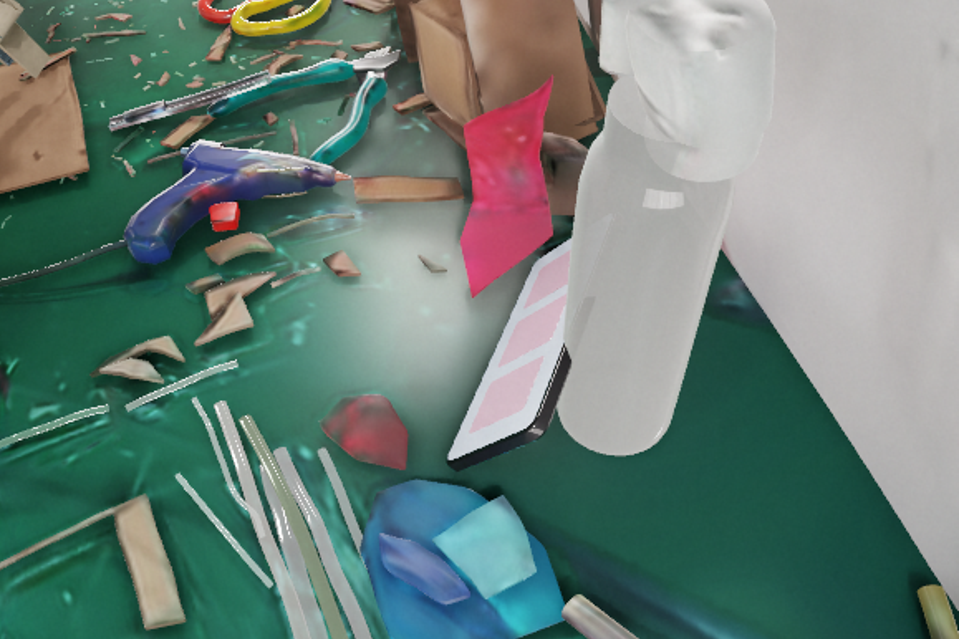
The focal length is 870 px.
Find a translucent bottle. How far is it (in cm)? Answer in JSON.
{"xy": [708, 116], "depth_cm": 29.8}
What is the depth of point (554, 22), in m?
0.570
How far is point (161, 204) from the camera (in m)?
0.568
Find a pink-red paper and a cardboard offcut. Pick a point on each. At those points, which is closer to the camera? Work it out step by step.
Pink-red paper: pixel (514, 143), depth ≈ 53.9 cm
Cardboard offcut: pixel (134, 548), depth ≈ 42.7 cm
Depths: 42.7 < 53.9
Closer to the camera: cardboard offcut
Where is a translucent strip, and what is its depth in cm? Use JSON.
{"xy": [290, 601], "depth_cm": 40.8}
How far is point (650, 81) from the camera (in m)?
0.310
